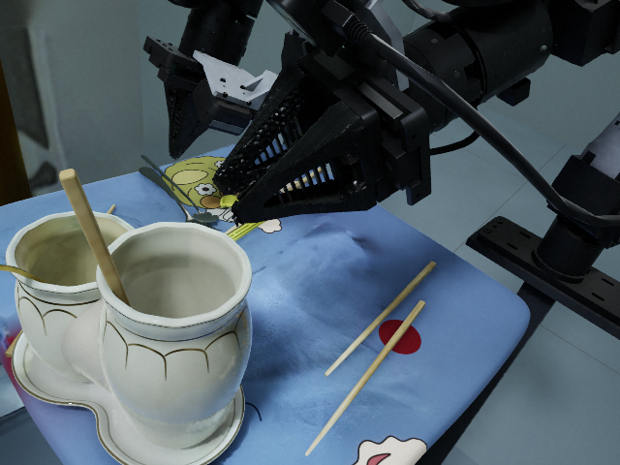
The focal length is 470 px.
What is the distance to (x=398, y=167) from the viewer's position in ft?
0.780

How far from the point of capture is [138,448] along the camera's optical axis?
333 mm

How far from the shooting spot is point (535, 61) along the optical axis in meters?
0.272

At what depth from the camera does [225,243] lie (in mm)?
299

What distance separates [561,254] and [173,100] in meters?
0.467

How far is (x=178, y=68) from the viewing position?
1.333 ft

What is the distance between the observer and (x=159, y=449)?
0.335m

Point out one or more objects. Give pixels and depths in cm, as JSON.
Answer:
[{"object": "beige chopstick", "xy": [419, 277], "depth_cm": 53.1}, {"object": "silver fork", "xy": [144, 170], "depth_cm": 61.3}]

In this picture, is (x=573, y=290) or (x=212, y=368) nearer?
(x=212, y=368)

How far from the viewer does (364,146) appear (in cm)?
23.5

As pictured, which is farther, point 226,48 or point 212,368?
point 226,48

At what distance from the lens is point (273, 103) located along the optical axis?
10.17 inches

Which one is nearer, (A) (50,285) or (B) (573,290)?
(A) (50,285)

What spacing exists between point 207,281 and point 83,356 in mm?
93

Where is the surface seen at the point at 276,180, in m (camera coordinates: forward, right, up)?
(0.241, -0.017, 0.027)

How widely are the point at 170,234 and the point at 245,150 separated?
8.2 cm

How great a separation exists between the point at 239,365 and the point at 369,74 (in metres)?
0.189

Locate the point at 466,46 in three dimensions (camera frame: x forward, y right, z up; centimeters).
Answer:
(25.3, 8.4, 10.0)
